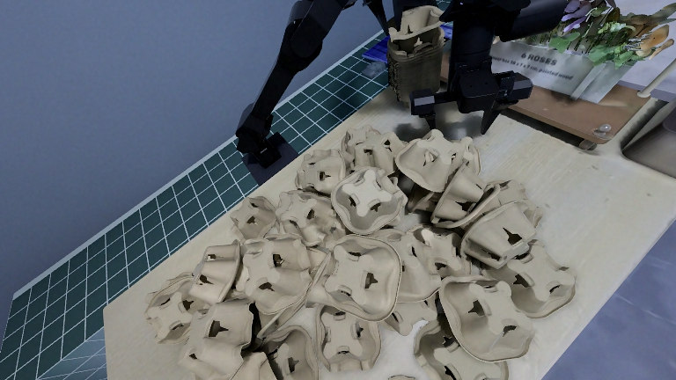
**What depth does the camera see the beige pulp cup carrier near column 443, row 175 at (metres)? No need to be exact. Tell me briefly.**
I'd say 0.33 meters.

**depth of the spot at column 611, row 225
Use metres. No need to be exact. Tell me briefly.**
Its depth is about 0.35 meters.

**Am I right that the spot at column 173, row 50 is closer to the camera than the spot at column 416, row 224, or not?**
nope

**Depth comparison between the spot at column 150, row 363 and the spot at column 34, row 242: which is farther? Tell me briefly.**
Farther: the spot at column 34, row 242

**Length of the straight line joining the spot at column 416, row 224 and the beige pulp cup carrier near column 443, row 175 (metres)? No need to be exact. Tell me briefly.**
About 0.13 meters.

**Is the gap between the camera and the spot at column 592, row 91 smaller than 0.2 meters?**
nope

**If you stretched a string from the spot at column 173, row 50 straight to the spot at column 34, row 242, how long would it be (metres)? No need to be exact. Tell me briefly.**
Looks like 1.11 meters.

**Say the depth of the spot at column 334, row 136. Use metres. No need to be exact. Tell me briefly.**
The camera is 0.59 meters from the spot at column 334, row 136.

